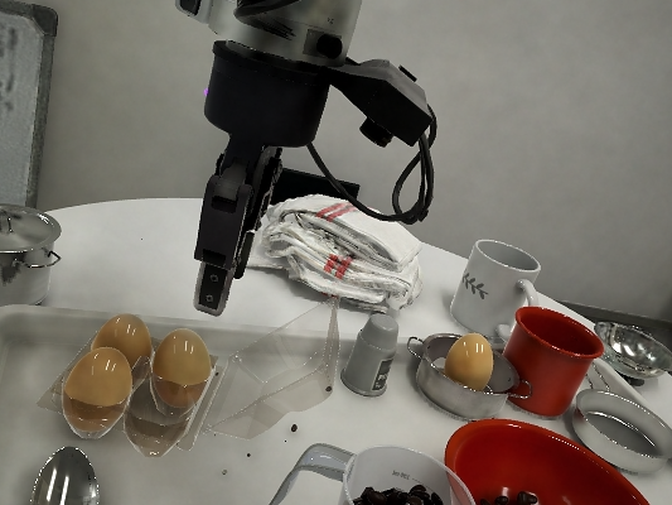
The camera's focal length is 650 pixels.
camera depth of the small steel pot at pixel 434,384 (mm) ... 624
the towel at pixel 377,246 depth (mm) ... 783
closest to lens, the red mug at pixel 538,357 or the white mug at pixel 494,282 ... red mug
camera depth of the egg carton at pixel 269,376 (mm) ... 521
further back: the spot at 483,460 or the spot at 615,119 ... spot at 615,119
